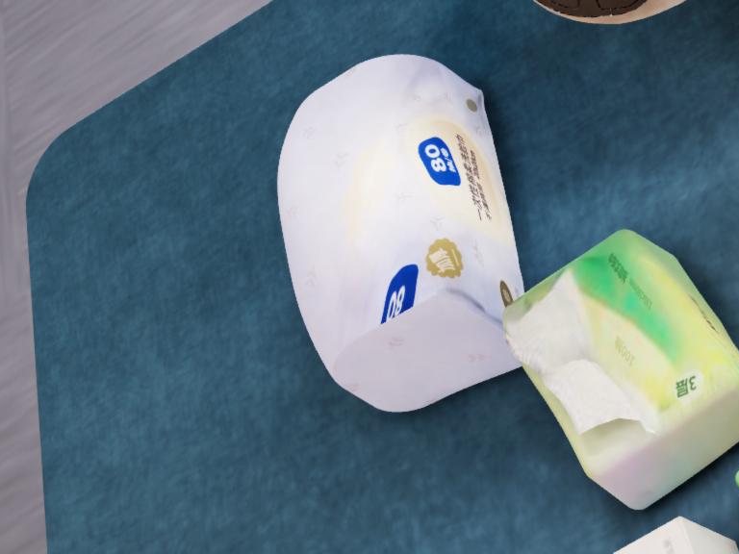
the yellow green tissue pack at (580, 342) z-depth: 1.23 m
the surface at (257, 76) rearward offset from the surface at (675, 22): 0.22 m
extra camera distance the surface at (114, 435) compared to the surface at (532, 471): 0.23 m
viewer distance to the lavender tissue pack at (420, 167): 1.31 m
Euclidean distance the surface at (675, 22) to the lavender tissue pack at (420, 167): 0.18 m
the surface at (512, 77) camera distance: 1.42 m
